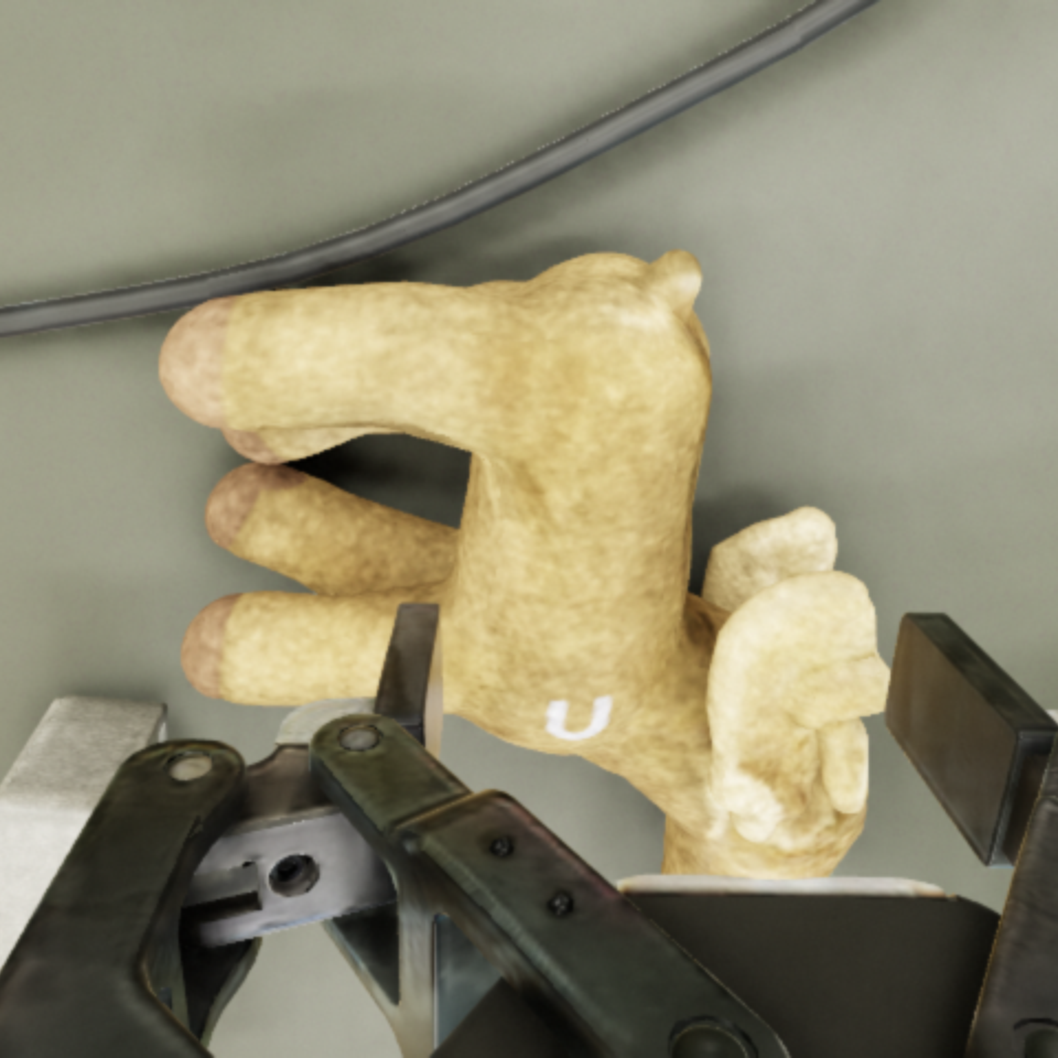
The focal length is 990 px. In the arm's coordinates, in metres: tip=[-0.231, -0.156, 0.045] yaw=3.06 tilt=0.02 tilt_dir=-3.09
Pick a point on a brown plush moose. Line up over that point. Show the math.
Brown plush moose: pixel (673, 671)
Going straight down, the gripper lands at: (632, 560)
Gap right in the picture ≈ 0.011 m
Gap up in the picture ≈ -0.030 m
Picture right, in the arm's axes = (cos(yaw), sin(yaw)) = (cos(3.06), sin(3.06)) = (-0.997, 0.082)
Picture up, in the arm's axes = (-sin(yaw), cos(yaw)) = (-0.082, -0.997)
Move = gap right * picture right + gap up * picture up = 0.011 * (-0.997, 0.082) + (-0.030) * (-0.082, -0.997) = (-0.009, 0.031) m
Goal = tip + move = (-0.231, -0.156) + (-0.009, 0.031) = (-0.240, -0.125) m
Distance to move = sqrt((-0.009)^2 + 0.031^2) = 0.032 m
Already lined up (within 0.02 m)? 0.032 >= 0.02, so no
